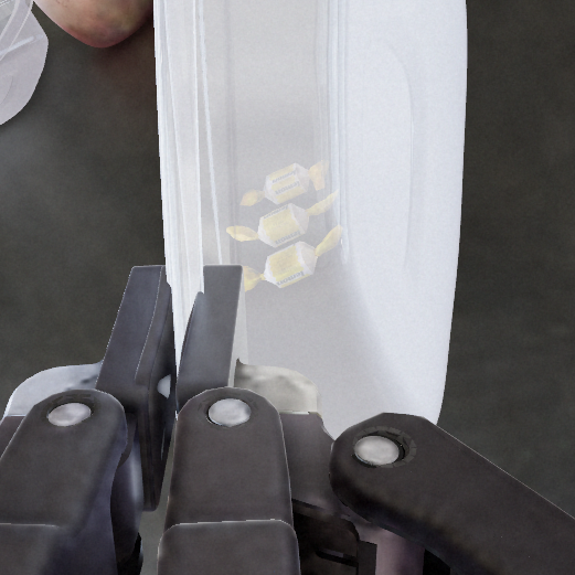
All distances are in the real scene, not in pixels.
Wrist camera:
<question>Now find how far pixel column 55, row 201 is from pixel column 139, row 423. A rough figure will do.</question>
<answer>19 inches</answer>
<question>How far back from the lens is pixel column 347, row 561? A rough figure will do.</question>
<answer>4 inches</answer>
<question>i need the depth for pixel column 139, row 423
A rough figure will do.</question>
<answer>4 inches</answer>
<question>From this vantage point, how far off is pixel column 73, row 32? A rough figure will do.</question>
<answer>26 inches</answer>
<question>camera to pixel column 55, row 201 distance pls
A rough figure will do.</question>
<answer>22 inches</answer>
